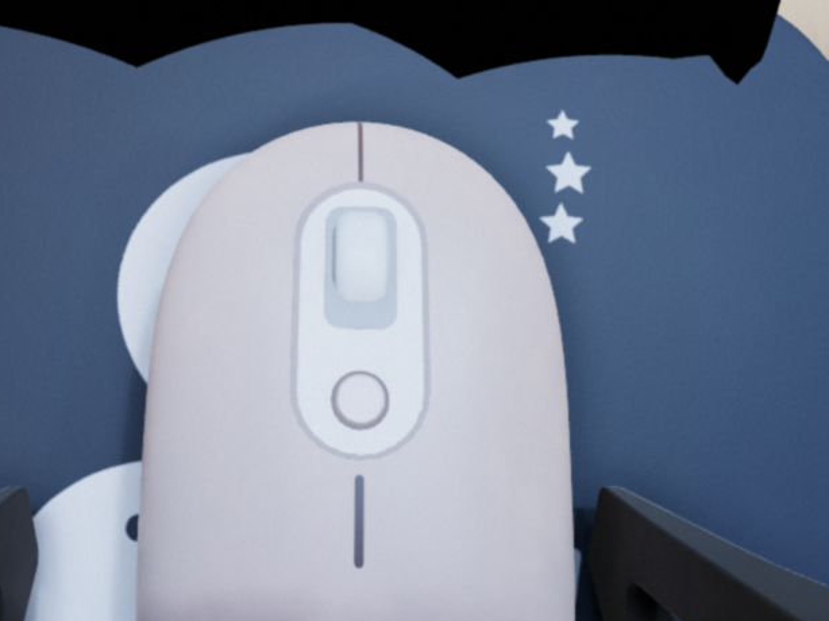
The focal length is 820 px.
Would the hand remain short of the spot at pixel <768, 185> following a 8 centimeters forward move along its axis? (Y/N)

N

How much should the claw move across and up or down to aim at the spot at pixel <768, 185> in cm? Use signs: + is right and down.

[7.8, -4.3]

